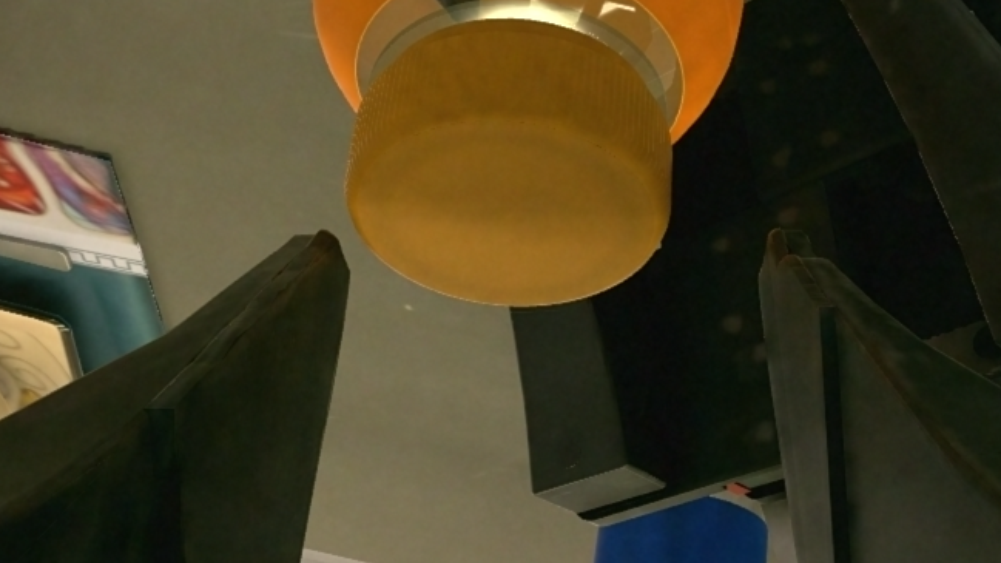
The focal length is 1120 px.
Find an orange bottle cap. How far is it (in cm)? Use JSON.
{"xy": [568, 213], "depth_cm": 13.2}
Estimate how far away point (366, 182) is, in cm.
12.9
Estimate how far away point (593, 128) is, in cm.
12.2
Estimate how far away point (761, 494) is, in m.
0.198
